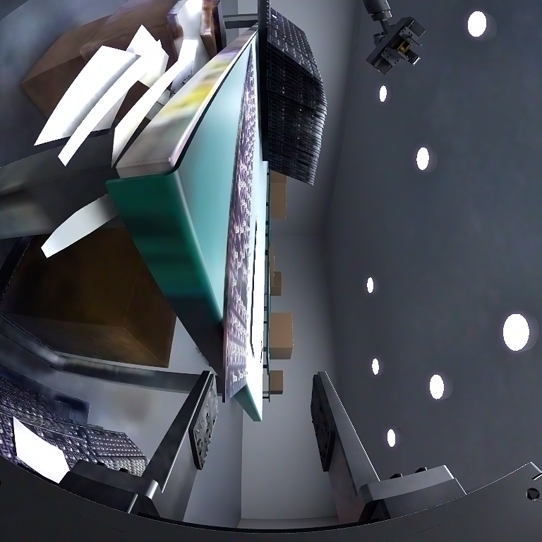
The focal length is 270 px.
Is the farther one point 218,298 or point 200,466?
point 218,298

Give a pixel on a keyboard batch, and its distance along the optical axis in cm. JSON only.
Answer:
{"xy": [293, 154], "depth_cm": 56.9}

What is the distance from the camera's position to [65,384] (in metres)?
0.781

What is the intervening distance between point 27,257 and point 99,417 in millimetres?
802

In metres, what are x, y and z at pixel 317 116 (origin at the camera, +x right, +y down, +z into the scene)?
(0.092, -0.304, 0.474)

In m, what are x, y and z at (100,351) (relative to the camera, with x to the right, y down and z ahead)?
(-0.492, 0.231, 0.662)

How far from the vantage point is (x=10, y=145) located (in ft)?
1.636

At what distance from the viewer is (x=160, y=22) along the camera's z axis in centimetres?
38.9

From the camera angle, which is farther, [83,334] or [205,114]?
[83,334]

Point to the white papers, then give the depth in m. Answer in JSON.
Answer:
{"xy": [82, 108], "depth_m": 0.071}

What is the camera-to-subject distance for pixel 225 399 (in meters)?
0.136

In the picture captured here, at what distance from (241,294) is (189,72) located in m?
0.193

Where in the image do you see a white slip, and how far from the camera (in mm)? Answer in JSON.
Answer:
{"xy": [38, 451], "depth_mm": 203}

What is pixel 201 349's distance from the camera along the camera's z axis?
0.187m

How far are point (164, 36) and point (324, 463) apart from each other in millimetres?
724

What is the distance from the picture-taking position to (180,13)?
38.2cm

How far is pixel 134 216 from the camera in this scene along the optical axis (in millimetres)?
83

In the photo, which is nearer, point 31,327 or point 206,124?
point 206,124

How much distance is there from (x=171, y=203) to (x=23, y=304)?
779mm

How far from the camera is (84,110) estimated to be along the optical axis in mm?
72
